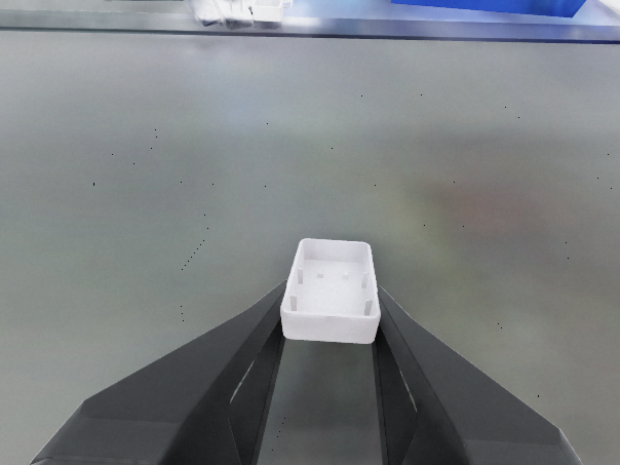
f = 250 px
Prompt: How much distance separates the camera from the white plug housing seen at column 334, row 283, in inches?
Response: The range from the camera to the white plug housing seen at column 334, row 283 is 4.9 in.

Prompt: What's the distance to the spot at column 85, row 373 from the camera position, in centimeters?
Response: From the lens, the spot at column 85, row 373 is about 13.9 cm away.

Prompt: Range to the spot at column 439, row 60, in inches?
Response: Measured from the camera, the spot at column 439, row 60 is 11.4 in away.

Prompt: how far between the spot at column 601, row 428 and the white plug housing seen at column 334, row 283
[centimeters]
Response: The vector from the spot at column 601, row 428 to the white plug housing seen at column 334, row 283 has a length of 14.6 cm.

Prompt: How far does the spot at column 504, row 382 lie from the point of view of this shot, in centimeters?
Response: Looking through the camera, the spot at column 504, row 382 is about 11.7 cm away.

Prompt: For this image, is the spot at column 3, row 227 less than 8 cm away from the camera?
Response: No.

